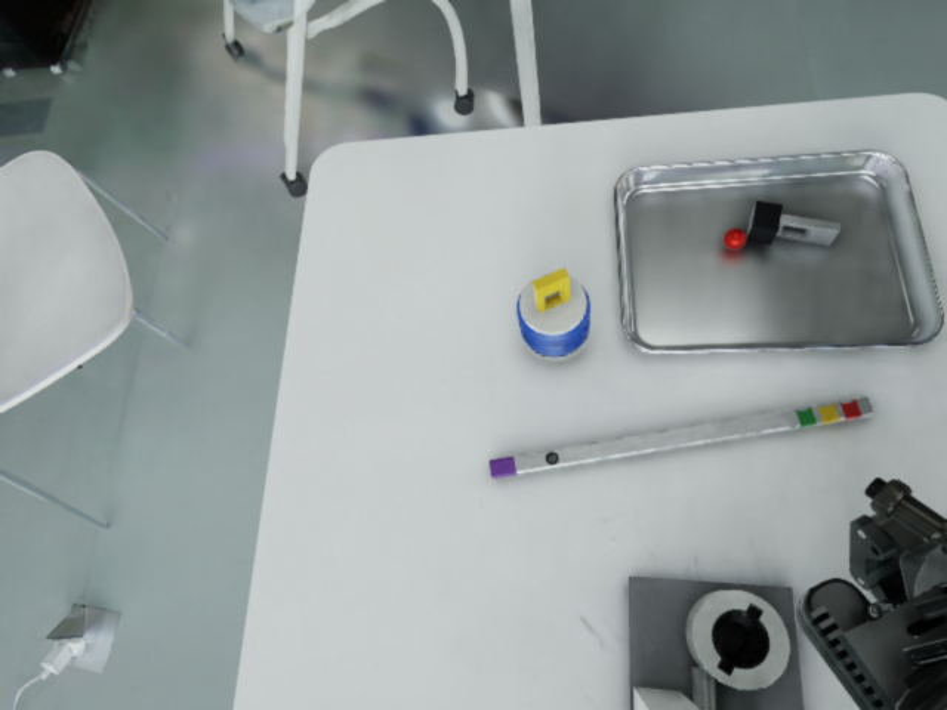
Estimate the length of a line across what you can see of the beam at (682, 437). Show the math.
True size ≈ 28.6 cm
Edge pixels: (490, 470), (871, 406)
Size in the image = √((871 − 490)² + (470 − 406)²) = 386 px
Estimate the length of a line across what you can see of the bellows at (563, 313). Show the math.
True size ≈ 5.5 cm
Edge pixels: (519, 327), (590, 306)
Size in the image = √((590 − 519)² + (327 − 306)²) = 74 px
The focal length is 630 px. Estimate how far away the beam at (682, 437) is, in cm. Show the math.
Distance from the camera = focal length × true size / size in the image = 630 × 28.6 / 386 = 46.7 cm
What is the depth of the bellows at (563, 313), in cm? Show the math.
Distance from the camera = focal length × true size / size in the image = 630 × 5.5 / 74 = 46.8 cm
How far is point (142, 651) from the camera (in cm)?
123.1
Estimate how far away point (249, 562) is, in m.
1.26
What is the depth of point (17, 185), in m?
1.12
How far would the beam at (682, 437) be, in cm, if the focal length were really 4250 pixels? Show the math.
Distance from the camera = focal length × true size / size in the image = 4250 × 28.6 / 386 = 314.9 cm
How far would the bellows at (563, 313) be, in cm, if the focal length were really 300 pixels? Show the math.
Distance from the camera = focal length × true size / size in the image = 300 × 5.5 / 74 = 22.3 cm
